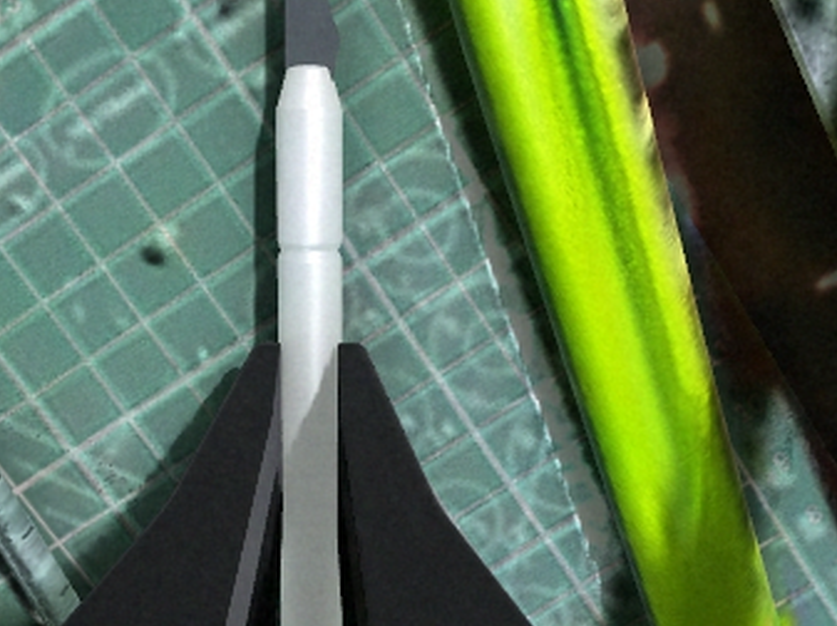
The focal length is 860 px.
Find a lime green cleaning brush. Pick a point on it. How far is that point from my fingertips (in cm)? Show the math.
Where the fingertips would meet: pixel (310, 375), depth ≈ 11.0 cm
Lime green cleaning brush: pixel (579, 120), depth ≈ 9.8 cm
Forward = object depth - fingertip depth = 9.8 - 11.0 = -1.2 cm
Right of the fingertips ≈ 3.1 cm
Down from the fingertips ≈ -3.0 cm
Straight-line distance = √(forward² + right² + down²) = √((-1.2)² + 3.1² + (-3.0)²) = 4.5 cm
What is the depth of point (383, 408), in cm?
9.0
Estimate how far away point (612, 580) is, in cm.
12.8
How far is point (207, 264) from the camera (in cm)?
11.8
